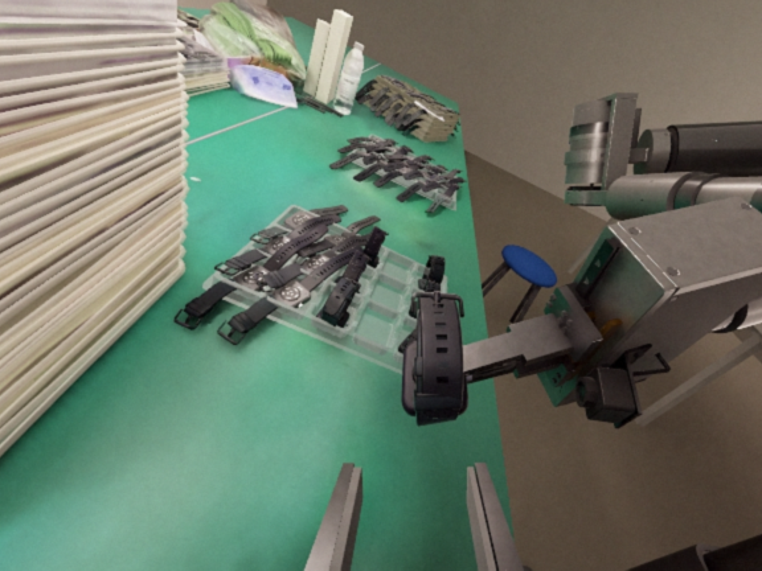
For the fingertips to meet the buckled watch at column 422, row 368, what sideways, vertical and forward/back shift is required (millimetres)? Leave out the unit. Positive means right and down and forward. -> [+4, -28, +36]
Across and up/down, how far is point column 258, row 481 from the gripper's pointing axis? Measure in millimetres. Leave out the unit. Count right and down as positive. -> [-131, +125]
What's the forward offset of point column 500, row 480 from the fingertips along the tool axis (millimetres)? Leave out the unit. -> 219
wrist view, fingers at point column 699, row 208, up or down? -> up
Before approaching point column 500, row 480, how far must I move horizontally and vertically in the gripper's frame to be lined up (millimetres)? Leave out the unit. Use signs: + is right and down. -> [+95, +197]
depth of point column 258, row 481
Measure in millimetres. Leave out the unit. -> 295
